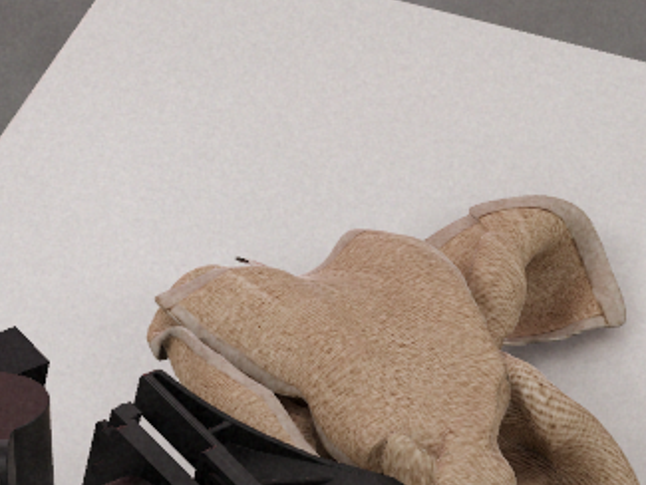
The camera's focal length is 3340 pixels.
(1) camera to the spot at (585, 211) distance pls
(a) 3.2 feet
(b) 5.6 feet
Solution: b
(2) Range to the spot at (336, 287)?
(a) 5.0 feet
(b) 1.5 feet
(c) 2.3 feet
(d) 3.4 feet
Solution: a
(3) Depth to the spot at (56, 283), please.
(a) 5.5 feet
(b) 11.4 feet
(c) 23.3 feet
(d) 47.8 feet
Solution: a
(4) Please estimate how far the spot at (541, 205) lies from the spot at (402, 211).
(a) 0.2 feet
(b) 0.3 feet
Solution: b
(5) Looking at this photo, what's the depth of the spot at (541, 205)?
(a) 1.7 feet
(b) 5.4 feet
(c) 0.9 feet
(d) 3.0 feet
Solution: b
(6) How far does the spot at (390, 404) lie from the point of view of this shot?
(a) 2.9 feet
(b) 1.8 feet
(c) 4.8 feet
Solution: c
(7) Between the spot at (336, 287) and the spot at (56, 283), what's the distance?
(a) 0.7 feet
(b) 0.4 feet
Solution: a
